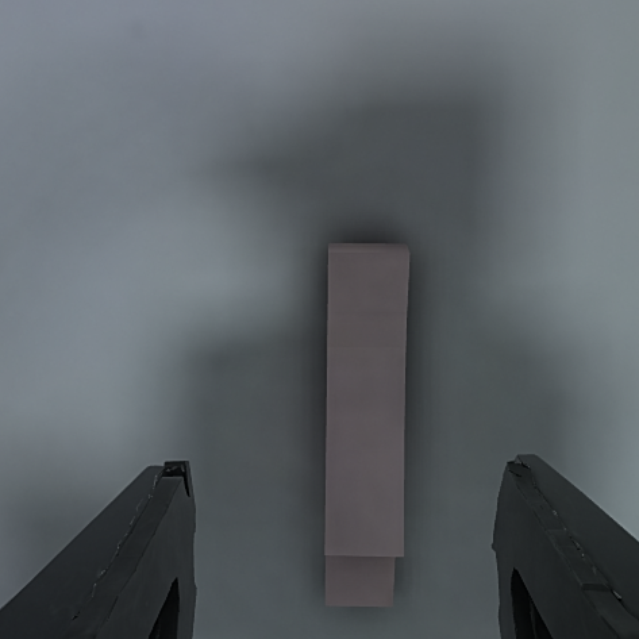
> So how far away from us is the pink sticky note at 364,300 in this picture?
0.194m.
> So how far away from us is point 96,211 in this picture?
0.198m.
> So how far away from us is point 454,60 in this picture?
0.184m.
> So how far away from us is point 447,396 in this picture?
0.212m.
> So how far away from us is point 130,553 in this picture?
0.074m.
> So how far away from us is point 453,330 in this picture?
0.206m.
